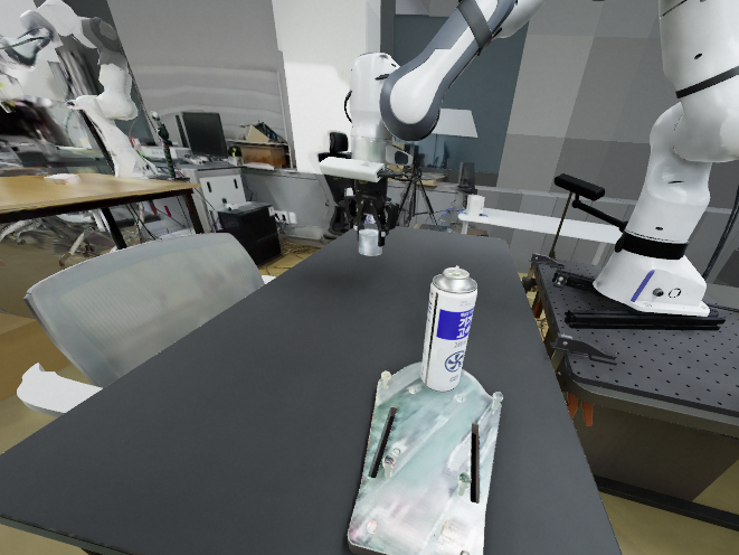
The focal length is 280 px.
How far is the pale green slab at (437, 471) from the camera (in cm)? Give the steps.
Physical size ≈ 14.3 cm
Edges: (365, 457), (490, 482)
Size in the image = √((490 - 365)² + (482 - 457)²) = 127 px
Depth = focal length · physical size / size in the image = 280 · 14.3 / 127 = 31.5 cm
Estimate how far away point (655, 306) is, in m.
0.610
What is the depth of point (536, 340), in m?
0.597
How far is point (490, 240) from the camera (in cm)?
125.9
